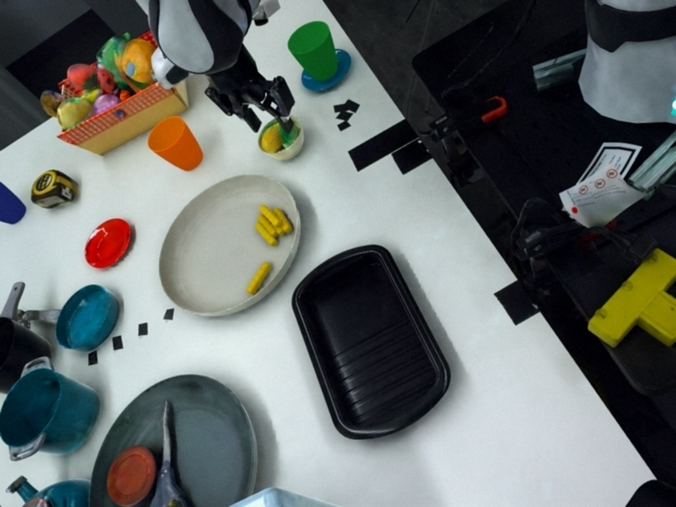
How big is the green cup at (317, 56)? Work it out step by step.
Real size ≈ 10.0 cm
Edges: (302, 25), (328, 78)
Size in the image = sqrt((328 - 302)^2 + (78 - 25)^2) = 59 px
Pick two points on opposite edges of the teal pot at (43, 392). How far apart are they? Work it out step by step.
Real size ≈ 13.4 cm
Edges: (7, 393), (80, 444)
Size in the image = sqrt((80 - 7)^2 + (444 - 393)^2) = 89 px
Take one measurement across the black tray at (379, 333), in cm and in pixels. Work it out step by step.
Real size ≈ 15.3 cm
Edges: (314, 369), (422, 315)
Size in the image = sqrt((422 - 314)^2 + (369 - 315)^2) = 121 px
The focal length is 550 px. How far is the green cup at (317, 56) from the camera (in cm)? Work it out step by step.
Distance from the camera = focal length * real size / size in the image = 550 * 10.0 / 59 = 93.2 cm
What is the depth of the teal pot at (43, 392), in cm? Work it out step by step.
Distance from the camera = focal length * real size / size in the image = 550 * 13.4 / 89 = 82.8 cm
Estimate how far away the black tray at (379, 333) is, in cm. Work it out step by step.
Distance from the camera = focal length * real size / size in the image = 550 * 15.3 / 121 = 69.5 cm
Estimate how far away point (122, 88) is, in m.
1.079
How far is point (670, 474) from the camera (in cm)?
116.7
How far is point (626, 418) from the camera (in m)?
1.246
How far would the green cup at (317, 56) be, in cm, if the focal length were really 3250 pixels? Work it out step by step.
Distance from the camera = focal length * real size / size in the image = 3250 * 10.0 / 59 = 550.8 cm
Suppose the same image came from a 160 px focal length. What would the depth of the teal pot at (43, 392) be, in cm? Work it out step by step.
Distance from the camera = focal length * real size / size in the image = 160 * 13.4 / 89 = 24.1 cm
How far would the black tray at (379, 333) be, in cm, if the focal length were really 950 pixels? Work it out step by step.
Distance from the camera = focal length * real size / size in the image = 950 * 15.3 / 121 = 120.1 cm
